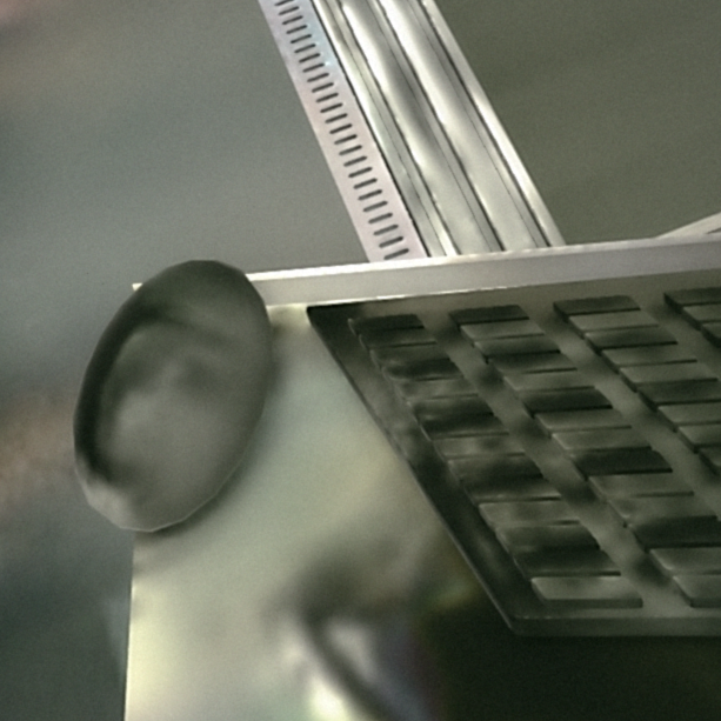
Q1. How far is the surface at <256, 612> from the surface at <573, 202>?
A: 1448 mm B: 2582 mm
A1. A: 1448 mm

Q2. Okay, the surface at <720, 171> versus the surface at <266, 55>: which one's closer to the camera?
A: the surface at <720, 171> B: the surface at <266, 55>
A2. B: the surface at <266, 55>

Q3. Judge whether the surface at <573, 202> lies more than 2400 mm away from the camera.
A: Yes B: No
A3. B: No

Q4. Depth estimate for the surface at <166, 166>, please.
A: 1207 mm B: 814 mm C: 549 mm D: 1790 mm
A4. B: 814 mm

